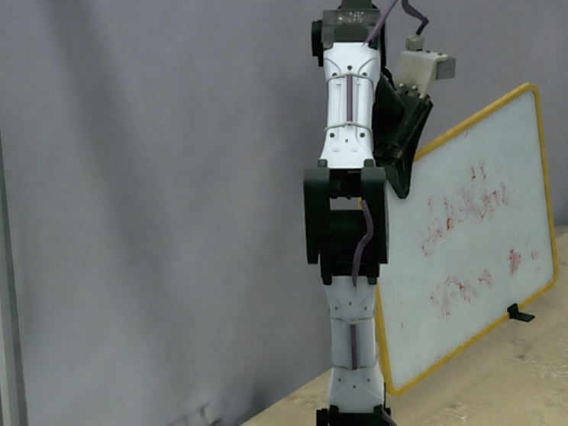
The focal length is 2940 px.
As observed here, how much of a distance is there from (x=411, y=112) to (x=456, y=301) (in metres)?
0.31

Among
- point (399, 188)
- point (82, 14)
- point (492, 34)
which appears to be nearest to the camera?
point (82, 14)

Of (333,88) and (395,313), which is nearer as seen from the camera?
(333,88)

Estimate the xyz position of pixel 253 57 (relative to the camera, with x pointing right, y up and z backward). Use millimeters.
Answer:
(-37, 187, -3547)

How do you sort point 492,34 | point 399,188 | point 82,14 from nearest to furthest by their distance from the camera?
point 82,14 → point 399,188 → point 492,34

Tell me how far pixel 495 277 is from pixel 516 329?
0.15 m

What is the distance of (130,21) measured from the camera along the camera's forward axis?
11.040 ft

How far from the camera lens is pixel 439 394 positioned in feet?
12.27

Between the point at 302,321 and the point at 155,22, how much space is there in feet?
1.78

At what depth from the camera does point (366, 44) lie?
132.39 inches

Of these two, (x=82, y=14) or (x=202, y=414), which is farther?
(x=202, y=414)

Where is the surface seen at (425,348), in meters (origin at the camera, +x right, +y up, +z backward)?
(0.177, -0.169, -3.669)

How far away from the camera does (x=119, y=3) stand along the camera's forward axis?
3.34 meters

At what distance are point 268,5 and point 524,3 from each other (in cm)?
52.6

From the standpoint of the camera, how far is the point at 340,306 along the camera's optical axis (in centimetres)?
334.0

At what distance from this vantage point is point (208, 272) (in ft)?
11.79

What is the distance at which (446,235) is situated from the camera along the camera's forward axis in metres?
3.66

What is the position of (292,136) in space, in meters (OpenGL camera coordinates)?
(0.010, 0.095, -3.645)

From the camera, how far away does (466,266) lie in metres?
3.70

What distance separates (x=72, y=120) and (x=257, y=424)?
555mm

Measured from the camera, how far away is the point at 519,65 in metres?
3.97

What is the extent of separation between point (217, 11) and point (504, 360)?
2.145 feet
